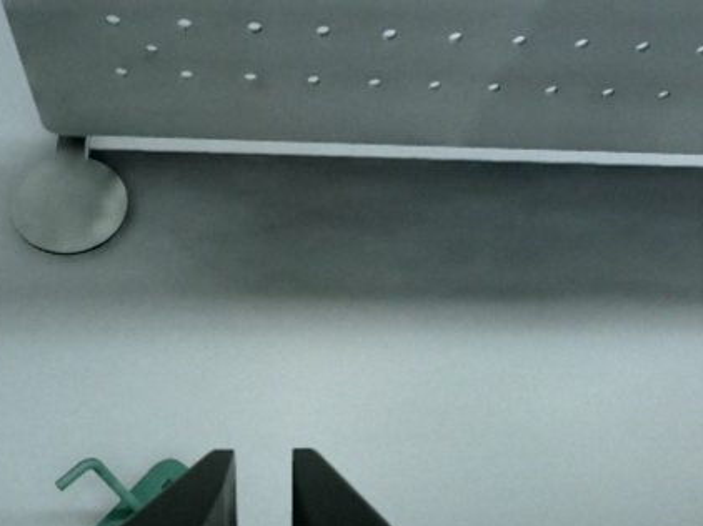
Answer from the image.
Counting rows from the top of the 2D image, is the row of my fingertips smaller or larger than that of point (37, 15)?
The row number is larger for the fingertips.
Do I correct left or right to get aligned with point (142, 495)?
Point (142, 495)? left.
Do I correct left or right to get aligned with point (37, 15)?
Point (37, 15)? left.
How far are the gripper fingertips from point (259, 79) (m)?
About 0.227 m from point (259, 79).
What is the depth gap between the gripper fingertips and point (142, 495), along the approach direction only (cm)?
13.6 cm or so.
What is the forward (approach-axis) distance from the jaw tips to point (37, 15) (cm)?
Estimated 19.7 cm.
